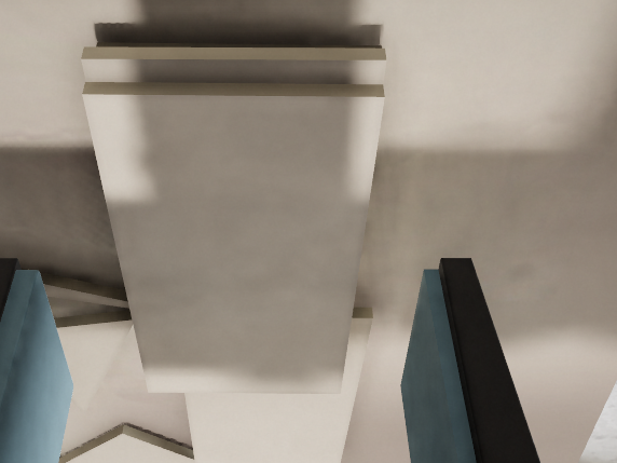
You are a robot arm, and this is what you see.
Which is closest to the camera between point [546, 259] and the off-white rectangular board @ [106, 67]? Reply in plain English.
Looks like the off-white rectangular board @ [106, 67].

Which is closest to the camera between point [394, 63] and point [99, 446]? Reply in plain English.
Looks like point [394, 63].

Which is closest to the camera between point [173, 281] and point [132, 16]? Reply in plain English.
Looks like point [132, 16].

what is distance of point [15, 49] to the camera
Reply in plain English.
10.2cm.

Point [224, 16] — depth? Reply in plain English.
About 9.9cm.

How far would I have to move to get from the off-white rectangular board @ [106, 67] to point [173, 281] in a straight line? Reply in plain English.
Estimated: 3.9cm.

